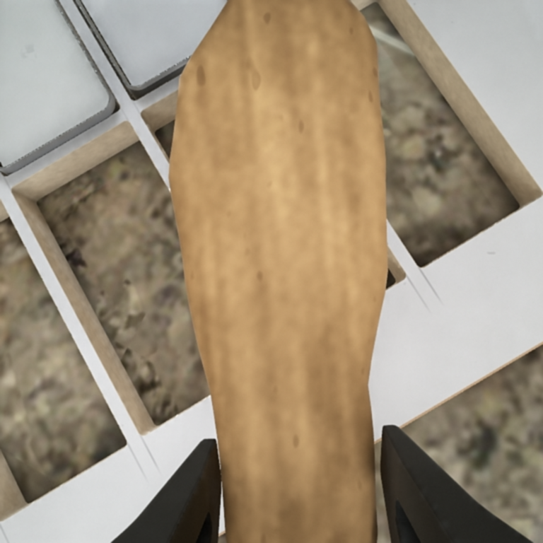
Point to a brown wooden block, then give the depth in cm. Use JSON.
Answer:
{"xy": [288, 326], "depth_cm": 9.8}

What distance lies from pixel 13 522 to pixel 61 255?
9.7cm

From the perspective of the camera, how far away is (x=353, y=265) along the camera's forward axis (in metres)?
0.100

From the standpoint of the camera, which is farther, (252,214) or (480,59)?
(480,59)

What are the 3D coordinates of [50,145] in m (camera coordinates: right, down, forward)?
(-0.083, -0.047, 0.183)

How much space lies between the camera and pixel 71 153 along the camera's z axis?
187 millimetres

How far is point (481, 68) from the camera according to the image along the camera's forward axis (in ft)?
0.595

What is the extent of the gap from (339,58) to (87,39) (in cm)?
13.1

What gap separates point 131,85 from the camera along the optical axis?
0.188 meters

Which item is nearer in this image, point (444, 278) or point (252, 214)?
point (252, 214)

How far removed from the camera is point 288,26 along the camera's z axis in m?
0.105

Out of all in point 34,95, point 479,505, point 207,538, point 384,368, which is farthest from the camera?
point 34,95

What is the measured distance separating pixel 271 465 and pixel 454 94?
161mm

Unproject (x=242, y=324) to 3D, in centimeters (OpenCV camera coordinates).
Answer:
(-0.6, 1.1, 9.9)

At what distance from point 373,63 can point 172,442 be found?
0.135 meters

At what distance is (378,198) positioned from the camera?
10.4 cm

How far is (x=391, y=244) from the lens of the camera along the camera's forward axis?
0.175 m

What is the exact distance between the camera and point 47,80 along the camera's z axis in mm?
191
